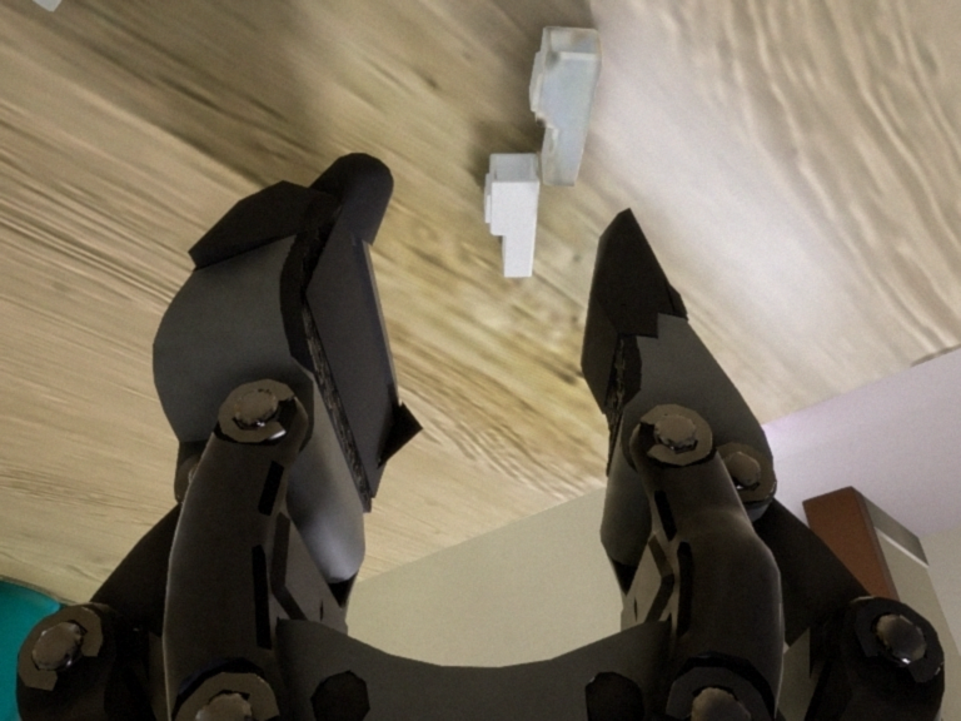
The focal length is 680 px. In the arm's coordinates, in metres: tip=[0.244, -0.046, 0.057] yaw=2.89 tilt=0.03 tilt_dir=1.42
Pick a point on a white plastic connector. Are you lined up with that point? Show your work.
White plastic connector: at (503, 204)
Where the gripper would land: (494, 223)
Gap right in the picture ≈ 0.001 m
Gap up in the picture ≈ 0.004 m
Picture right, in the arm's axes = (cos(yaw), sin(yaw)) = (cos(2.89), sin(2.89)) = (-0.969, 0.249)
Picture up, in the arm's axes = (-sin(yaw), cos(yaw)) = (-0.249, -0.969)
Move = gap right * picture right + gap up * picture up = 0.001 * (-0.969, 0.249) + 0.004 * (-0.249, -0.969) = (-0.002, -0.004) m
New position = tip + move = (0.244, -0.046) + (-0.002, -0.004) = (0.242, -0.050) m
Distance to move = sqrt((-0.002)^2 + (-0.004)^2) = 0.004 m
Lined up (within 0.02 m)? 0.004 < 0.02, so yes
